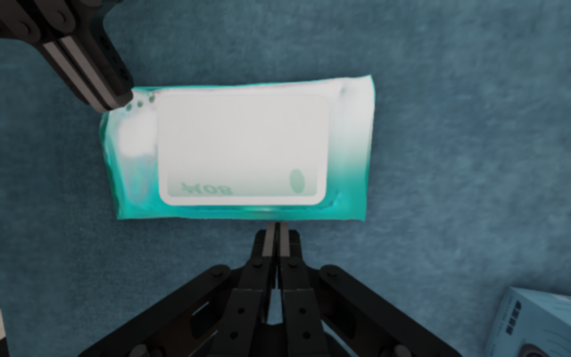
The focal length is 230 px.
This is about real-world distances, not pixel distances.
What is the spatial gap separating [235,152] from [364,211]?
9.7cm

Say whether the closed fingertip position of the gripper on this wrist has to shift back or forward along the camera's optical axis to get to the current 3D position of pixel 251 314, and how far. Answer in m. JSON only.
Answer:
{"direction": "back", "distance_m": 0.070}

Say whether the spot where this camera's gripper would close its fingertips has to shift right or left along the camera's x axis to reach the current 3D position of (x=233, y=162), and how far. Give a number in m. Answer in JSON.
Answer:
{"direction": "left", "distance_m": 0.028}

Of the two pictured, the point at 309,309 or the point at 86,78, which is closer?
the point at 309,309

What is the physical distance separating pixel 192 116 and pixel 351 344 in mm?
144

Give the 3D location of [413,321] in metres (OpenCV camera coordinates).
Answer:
(0.047, 0.053, 0.086)

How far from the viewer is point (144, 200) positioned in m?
0.16

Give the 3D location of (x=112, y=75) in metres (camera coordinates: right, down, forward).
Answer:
(-0.094, -0.056, 0.127)

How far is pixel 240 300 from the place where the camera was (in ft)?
0.29

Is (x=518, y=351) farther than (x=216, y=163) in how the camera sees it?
Yes

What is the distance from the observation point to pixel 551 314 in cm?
16.7

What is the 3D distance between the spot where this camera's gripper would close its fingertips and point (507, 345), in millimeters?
215

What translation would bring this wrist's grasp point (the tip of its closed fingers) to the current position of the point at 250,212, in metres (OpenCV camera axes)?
(-0.019, -0.017, 0.004)

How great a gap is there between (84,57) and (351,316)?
0.18 m

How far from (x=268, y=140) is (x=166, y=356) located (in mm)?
112

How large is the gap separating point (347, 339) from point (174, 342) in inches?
2.78

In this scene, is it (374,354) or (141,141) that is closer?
(374,354)

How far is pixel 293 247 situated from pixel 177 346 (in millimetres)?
69

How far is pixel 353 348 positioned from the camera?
98 mm

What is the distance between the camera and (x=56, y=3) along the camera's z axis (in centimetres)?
10.2

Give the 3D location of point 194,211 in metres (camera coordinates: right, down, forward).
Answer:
(-0.061, 0.022, 0.157)

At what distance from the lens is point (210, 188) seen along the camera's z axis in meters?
0.15

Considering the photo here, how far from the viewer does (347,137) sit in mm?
147

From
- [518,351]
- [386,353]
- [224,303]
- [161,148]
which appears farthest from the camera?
[518,351]

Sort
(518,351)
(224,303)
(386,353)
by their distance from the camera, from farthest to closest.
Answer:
1. (518,351)
2. (224,303)
3. (386,353)

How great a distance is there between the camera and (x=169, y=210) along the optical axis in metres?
0.16

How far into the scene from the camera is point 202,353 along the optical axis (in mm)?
76
